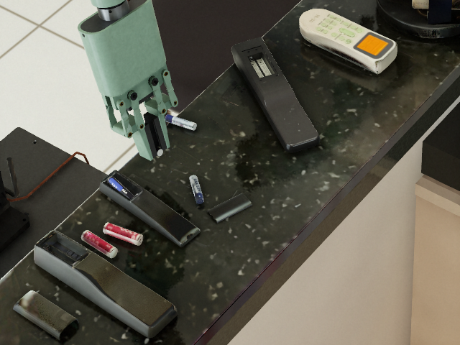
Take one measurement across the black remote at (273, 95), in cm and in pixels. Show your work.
Real size: about 4.8 cm
Edges: (259, 104), (290, 86)
Apparent size = sqrt((290 - 259)^2 + (104 - 86)^2) = 36 px
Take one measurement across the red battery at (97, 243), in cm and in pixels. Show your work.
Real size: about 5.2 cm
Edges: (82, 233), (116, 255)
Apparent size = sqrt((116 - 82)^2 + (255 - 233)^2) = 40 px
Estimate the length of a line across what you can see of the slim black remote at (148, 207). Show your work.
Real size: about 3.5 cm
Edges: (141, 219), (156, 197)
Apparent size = sqrt((156 - 141)^2 + (219 - 197)^2) = 27 px
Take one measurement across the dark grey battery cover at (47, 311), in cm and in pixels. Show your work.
Real size: about 3.3 cm
Edges: (38, 326), (53, 303)
Apparent size = sqrt((53 - 38)^2 + (326 - 303)^2) = 27 px
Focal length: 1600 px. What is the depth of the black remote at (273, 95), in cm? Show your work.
Distance = focal length * real size / apparent size = 1600 * 4.8 / 36 = 213.3 cm
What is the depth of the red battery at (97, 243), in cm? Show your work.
Distance = focal length * real size / apparent size = 1600 * 5.2 / 40 = 208.0 cm
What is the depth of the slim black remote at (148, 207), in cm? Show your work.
Distance = focal length * real size / apparent size = 1600 * 3.5 / 27 = 207.4 cm
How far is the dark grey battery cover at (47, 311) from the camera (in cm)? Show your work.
Distance = focal length * real size / apparent size = 1600 * 3.3 / 27 = 195.6 cm
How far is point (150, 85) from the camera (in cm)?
196.4
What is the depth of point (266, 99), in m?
2.121
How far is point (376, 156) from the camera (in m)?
2.075
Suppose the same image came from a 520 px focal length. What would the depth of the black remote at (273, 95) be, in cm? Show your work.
Distance = focal length * real size / apparent size = 520 * 4.8 / 36 = 69.3 cm
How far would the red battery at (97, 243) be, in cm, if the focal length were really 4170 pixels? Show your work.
Distance = focal length * real size / apparent size = 4170 * 5.2 / 40 = 542.1 cm
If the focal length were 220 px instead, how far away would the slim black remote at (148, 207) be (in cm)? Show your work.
Distance = focal length * real size / apparent size = 220 * 3.5 / 27 = 28.5 cm
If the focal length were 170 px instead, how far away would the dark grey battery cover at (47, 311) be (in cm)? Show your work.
Distance = focal length * real size / apparent size = 170 * 3.3 / 27 = 20.8 cm
